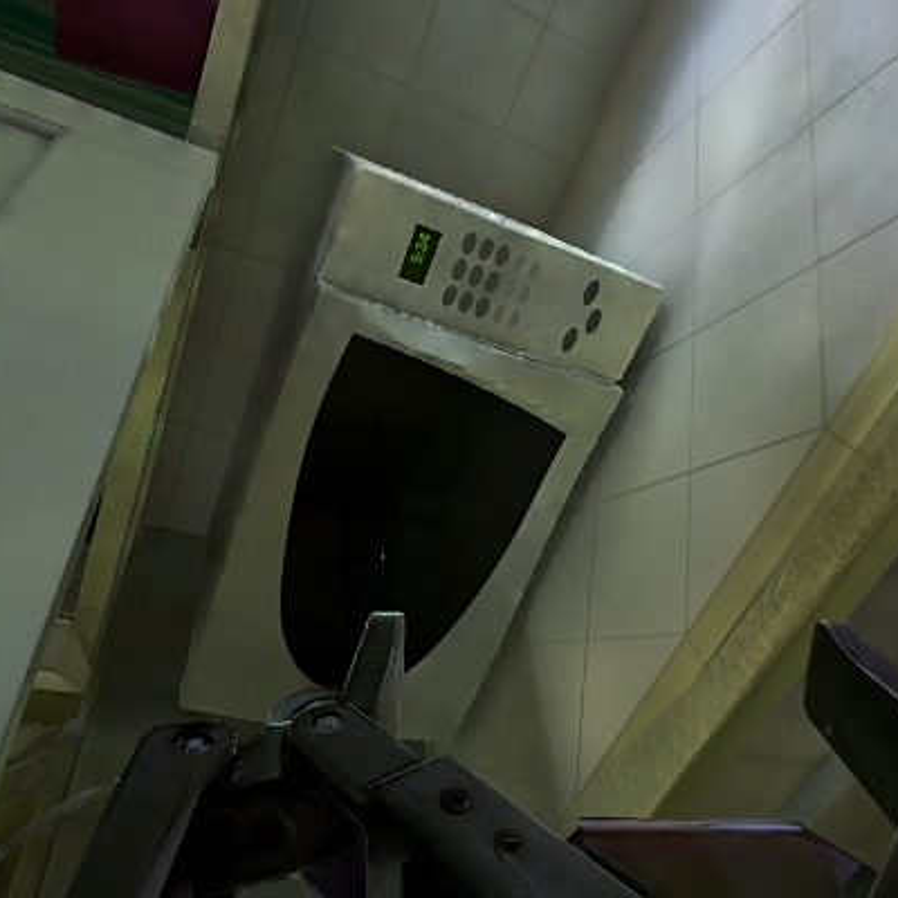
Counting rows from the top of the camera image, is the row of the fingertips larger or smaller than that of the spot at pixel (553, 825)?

smaller

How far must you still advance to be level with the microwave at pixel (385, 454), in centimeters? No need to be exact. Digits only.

36

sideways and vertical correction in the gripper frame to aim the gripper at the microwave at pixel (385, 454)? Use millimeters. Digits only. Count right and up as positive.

(-96, -41)

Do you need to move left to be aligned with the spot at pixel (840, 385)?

no

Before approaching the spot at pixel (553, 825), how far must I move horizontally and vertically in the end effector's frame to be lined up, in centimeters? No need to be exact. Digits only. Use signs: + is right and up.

(3, -30)

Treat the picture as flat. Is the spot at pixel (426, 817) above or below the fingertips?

below

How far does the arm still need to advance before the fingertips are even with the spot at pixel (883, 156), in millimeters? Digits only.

280

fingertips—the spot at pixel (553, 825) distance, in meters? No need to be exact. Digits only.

0.42

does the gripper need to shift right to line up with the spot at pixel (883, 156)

yes

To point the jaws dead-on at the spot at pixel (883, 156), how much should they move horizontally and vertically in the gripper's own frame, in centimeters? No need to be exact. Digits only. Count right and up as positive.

(20, 15)

